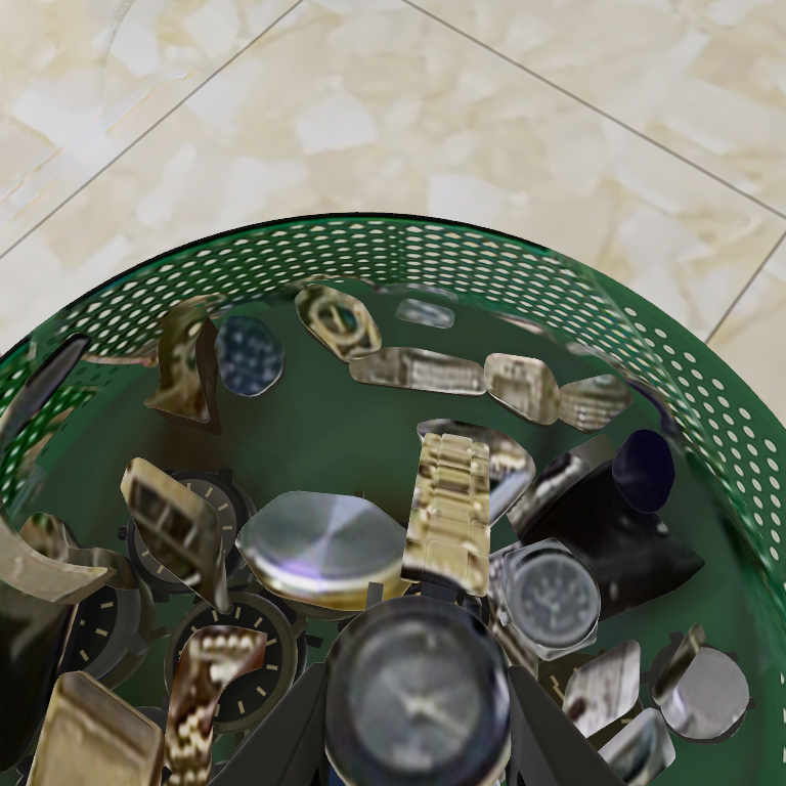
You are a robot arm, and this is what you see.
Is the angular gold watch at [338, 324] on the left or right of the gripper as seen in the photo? Left
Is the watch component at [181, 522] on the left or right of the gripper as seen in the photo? Left
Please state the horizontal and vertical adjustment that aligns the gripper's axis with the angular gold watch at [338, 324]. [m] Left: 0.025m, up: 0.034m
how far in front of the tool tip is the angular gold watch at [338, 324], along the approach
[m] 0.118m
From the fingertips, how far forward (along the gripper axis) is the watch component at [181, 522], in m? 0.063m
